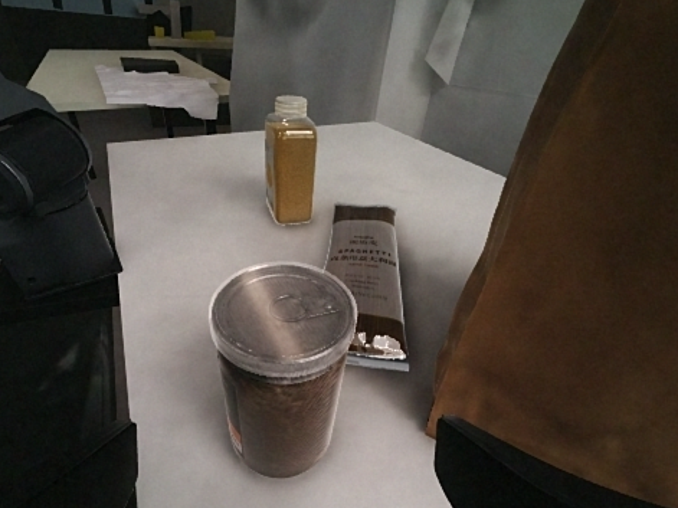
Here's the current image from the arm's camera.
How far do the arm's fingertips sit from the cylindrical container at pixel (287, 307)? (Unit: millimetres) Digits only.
70
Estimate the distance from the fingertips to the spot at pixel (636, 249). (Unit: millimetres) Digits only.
140
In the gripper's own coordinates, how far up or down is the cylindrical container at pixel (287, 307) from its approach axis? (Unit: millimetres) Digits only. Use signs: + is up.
33
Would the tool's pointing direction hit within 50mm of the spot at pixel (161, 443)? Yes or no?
no
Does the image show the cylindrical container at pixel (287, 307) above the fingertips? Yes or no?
yes
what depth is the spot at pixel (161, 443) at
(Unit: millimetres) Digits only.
237
